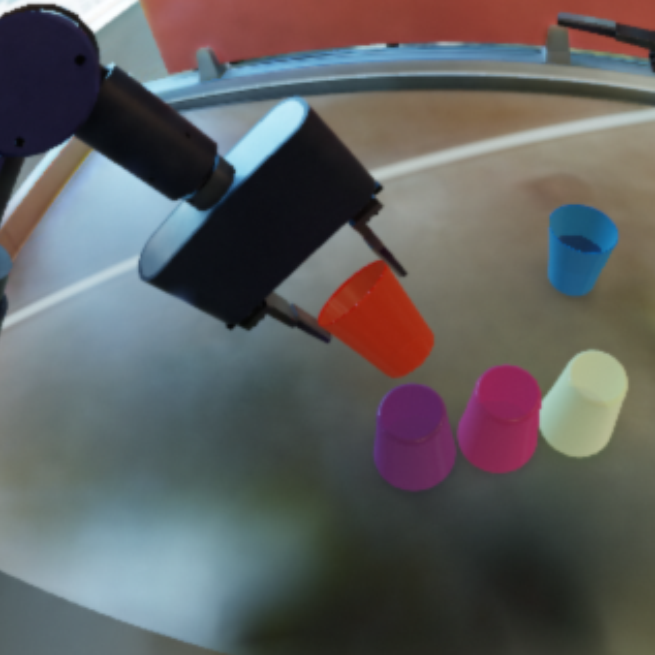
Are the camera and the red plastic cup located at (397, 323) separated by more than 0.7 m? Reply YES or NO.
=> NO
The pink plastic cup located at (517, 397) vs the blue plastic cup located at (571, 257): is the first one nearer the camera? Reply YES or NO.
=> YES
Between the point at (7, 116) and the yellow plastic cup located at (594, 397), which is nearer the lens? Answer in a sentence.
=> That would be the point at (7, 116).
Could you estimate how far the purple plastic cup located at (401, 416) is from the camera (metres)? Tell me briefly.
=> About 0.400 m.
